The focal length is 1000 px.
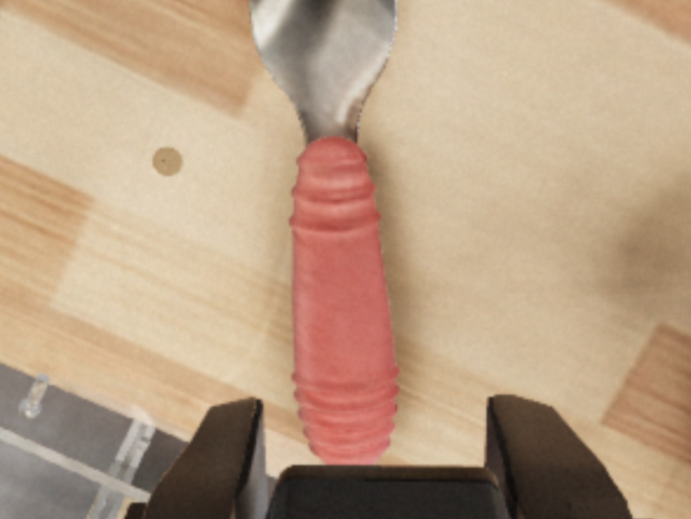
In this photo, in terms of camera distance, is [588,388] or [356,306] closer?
[356,306]

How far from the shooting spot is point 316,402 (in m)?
0.234

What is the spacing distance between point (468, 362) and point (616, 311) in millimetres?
38

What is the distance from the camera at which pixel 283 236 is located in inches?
9.27

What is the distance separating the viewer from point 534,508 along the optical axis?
154 millimetres

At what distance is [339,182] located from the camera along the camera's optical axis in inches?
8.57

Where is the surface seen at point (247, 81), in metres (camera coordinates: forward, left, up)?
(0.222, 0.022, 0.040)

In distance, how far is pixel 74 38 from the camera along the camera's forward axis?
219mm

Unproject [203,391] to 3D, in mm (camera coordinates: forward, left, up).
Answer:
(251, 35, -32)

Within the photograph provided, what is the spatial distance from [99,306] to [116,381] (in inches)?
0.80

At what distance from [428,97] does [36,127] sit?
8.9cm

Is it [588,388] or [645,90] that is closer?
[645,90]

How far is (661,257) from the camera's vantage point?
9.24 inches

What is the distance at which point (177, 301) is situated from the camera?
0.795ft

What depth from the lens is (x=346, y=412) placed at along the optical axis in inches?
9.18

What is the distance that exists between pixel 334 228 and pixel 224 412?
0.052 metres
